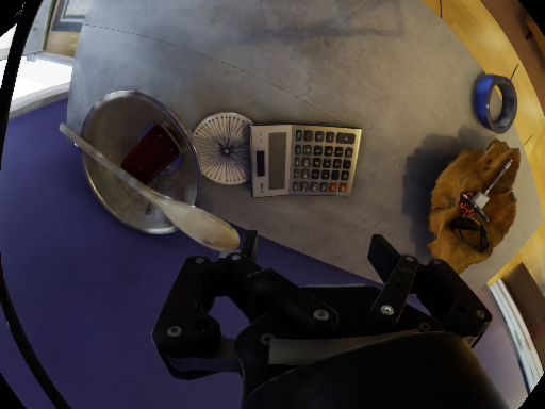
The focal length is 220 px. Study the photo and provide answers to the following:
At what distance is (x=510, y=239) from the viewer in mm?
350

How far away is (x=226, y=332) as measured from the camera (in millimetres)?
241

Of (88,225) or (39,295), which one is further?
(88,225)

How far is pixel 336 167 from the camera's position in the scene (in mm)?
281

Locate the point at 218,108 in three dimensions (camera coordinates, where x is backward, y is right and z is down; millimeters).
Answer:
(-259, -69, -124)

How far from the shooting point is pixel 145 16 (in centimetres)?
18.2

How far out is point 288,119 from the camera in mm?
264

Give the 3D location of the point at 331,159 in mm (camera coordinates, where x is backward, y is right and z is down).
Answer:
(-277, 77, -59)

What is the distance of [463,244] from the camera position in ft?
1.110

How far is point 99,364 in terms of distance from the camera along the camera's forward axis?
0.134 meters

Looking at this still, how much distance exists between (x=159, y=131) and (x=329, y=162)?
22.5 centimetres

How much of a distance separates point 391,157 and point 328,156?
98 mm

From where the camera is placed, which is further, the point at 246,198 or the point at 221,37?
the point at 246,198

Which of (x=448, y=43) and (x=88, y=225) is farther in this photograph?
(x=88, y=225)

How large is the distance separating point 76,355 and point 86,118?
273mm

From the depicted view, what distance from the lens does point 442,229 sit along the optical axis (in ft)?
1.061

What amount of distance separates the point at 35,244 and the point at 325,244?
464 millimetres
